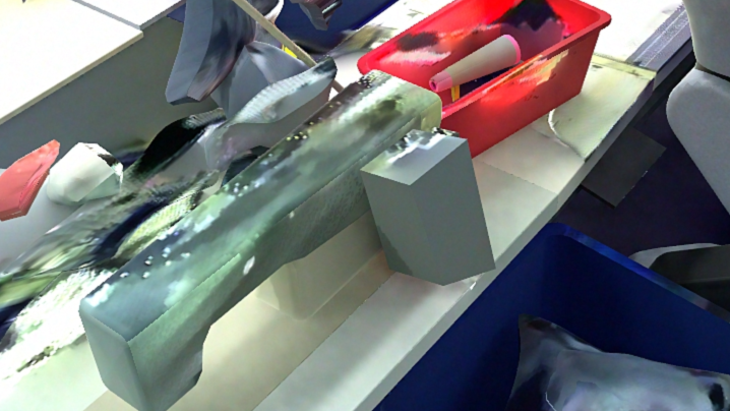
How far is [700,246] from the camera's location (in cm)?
213.1

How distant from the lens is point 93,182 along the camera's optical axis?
4.970 ft

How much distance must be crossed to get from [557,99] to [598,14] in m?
0.154

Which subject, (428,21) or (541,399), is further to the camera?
(428,21)

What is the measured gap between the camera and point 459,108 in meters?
1.533

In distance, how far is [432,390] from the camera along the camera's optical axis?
157.8 cm

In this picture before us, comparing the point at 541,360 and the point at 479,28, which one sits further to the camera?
the point at 479,28

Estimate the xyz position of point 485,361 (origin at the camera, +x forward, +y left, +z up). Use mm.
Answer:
(1680, -198, -257)

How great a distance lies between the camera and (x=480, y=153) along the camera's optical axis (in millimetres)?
1666

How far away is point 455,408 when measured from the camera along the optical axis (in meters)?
1.669

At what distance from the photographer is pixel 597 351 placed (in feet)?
5.131

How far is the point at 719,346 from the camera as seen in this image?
1563 millimetres

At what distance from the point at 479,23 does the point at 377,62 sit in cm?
24.0

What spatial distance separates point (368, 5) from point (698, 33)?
736 mm

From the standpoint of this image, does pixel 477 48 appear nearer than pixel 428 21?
No

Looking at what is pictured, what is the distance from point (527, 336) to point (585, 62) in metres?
0.483

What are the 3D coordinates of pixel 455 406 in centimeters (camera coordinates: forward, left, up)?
(166.6, -14.9, -32.8)
